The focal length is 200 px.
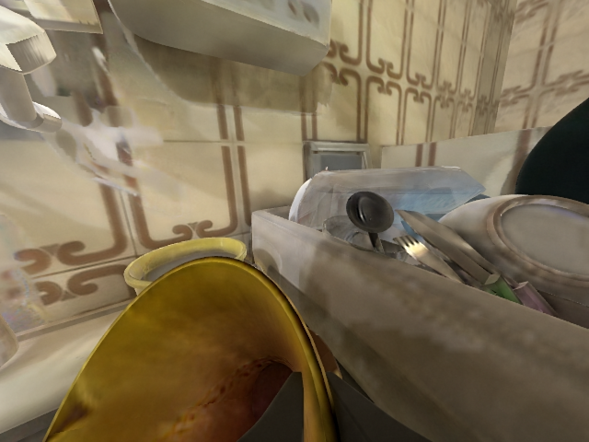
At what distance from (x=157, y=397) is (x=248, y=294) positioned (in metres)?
0.075

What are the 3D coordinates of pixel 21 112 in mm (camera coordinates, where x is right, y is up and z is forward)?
(-214, 85, 161)

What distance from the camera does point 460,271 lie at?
0.500ft

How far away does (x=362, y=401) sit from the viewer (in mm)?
41

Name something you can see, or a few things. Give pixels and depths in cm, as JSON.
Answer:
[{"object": "fork", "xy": [421, 256], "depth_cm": 13.6}, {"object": "dark ladle", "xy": [369, 219], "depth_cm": 14.8}, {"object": "green handled knife", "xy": [500, 284], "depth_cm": 11.0}]

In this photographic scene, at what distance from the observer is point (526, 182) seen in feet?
0.925

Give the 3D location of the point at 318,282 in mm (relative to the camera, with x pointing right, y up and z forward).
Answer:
(22, -56, 187)

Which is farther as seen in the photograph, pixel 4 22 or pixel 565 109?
pixel 565 109

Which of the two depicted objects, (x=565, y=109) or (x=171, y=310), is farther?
(x=565, y=109)

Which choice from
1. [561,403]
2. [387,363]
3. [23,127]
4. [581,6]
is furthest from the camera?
[581,6]

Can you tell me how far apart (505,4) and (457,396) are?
124.5 centimetres

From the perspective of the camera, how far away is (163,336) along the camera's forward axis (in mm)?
105

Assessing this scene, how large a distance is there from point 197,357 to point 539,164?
432 mm

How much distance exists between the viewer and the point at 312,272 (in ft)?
0.638

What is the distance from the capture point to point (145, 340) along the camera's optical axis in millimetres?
102

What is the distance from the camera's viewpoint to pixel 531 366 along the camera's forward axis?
0.245 feet

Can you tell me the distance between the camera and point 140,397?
3.90 inches

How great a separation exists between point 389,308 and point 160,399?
132mm
